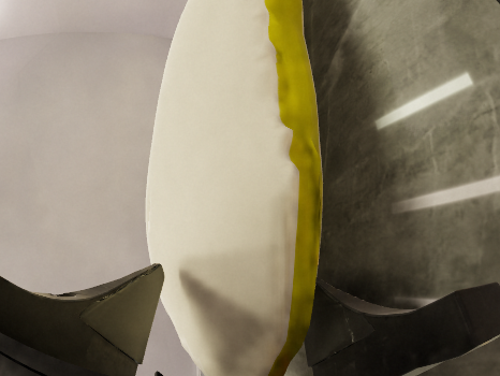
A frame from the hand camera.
Prompt: hmm, the cream pillow near column 260, row 102... left of my hand or right?
Response: right

Prompt: In image terms, is the spot at column 323, row 75 left of the end effector?
Response: nope

Prompt: How far away is the spot at column 362, row 5 from the hand's fingertips? Roughly is fine. Don't use digits.
Response: nineteen centimetres

Prompt: Forward gap along the tool axis between gripper tips and the cream pillow near column 260, row 102? Roughly is fine. Don't use digits.
Response: three centimetres

Prompt: how much distance between gripper fingers and the spot at column 226, row 171
Roughly is fine. Don't use digits.
Response: six centimetres

